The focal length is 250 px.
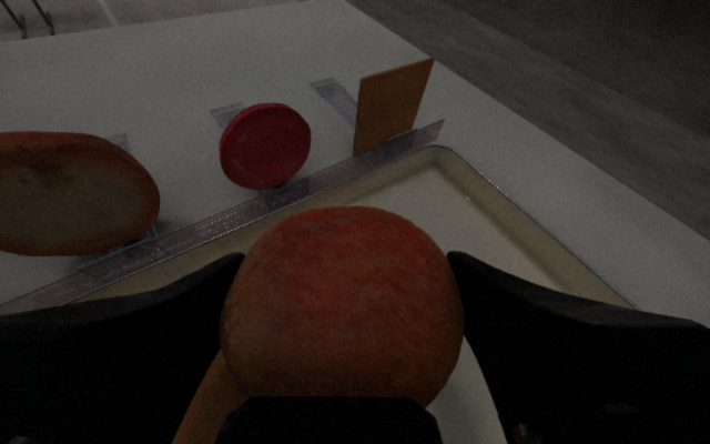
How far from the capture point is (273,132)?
0.651 ft

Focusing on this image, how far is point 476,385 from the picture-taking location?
0.575 feet

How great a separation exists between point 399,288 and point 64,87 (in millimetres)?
474

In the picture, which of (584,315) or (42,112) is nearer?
(584,315)

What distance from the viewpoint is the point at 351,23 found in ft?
1.592

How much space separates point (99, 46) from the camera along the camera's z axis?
367mm

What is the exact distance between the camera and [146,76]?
0.338m

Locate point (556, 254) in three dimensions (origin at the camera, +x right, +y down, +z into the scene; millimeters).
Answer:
(176, 29, 221)

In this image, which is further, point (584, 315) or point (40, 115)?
point (40, 115)

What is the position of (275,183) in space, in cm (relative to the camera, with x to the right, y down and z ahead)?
(-7.7, -3.7, 24.4)

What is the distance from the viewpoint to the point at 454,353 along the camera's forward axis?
3.32 inches

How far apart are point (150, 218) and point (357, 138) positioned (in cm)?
19.4

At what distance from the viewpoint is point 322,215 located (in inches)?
4.19

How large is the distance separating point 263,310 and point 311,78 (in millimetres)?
379

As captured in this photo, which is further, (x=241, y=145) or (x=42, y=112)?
(x=42, y=112)

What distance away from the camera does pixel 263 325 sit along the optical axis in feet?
0.251

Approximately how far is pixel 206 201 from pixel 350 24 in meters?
0.450
